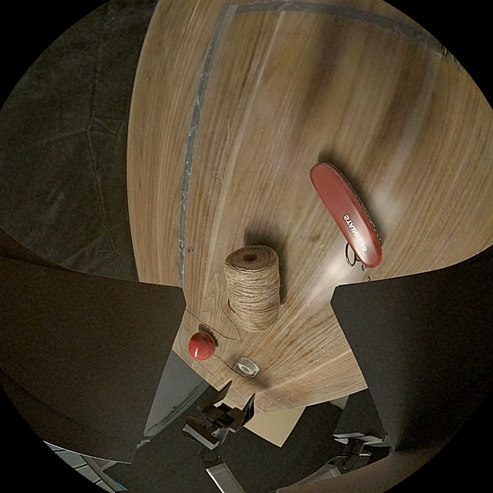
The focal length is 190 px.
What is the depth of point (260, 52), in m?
0.144
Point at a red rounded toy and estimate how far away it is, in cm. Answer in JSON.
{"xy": [203, 347], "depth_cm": 44.9}
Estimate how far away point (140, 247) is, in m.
0.538
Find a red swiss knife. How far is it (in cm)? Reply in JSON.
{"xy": [357, 234], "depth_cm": 15.4}
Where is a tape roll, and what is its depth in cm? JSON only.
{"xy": [249, 368], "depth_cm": 41.3}
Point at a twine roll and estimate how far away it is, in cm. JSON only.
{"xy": [260, 299], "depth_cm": 22.3}
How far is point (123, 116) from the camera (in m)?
0.329
